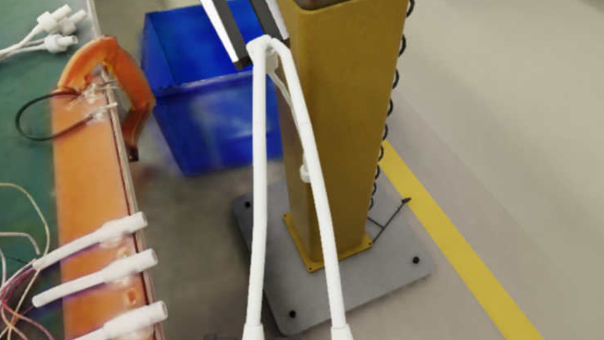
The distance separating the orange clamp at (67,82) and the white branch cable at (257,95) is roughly 33.0 cm.
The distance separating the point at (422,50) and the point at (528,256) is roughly 94.5 cm.
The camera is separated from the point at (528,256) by 106.0 cm.
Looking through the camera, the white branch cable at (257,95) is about 14.3 cm away.
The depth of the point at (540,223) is 112.0 cm.
